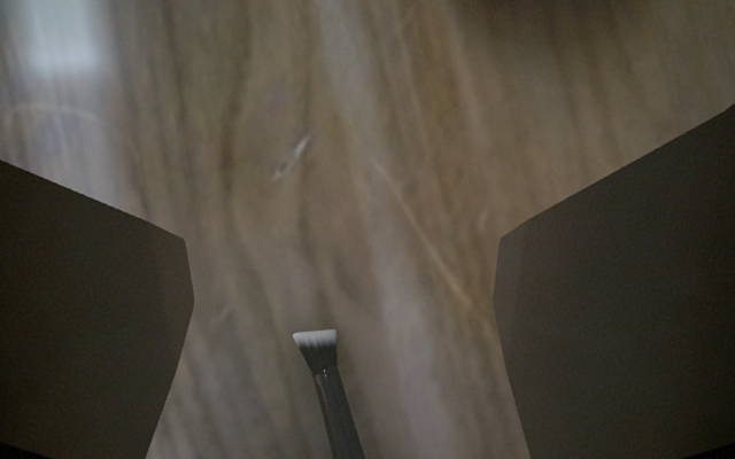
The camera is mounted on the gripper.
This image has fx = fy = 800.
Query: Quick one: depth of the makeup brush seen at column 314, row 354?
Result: It's roughly 201 millimetres from the lens.
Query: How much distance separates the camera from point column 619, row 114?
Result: 223 millimetres or so.
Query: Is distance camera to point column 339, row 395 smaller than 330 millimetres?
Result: yes
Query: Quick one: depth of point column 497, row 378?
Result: Roughly 218 millimetres from the viewpoint.
